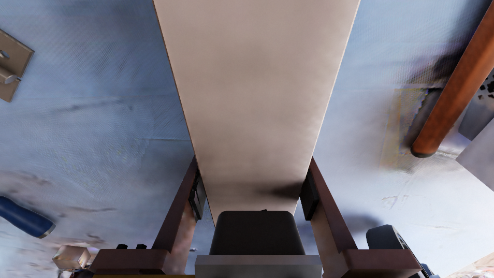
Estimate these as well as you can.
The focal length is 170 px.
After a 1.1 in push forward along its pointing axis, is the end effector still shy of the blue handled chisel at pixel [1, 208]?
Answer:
yes
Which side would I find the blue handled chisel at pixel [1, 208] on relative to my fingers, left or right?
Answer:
Going by the photo, left.
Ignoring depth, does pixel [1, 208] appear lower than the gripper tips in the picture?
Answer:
Yes.
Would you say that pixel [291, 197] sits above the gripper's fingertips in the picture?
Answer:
No.
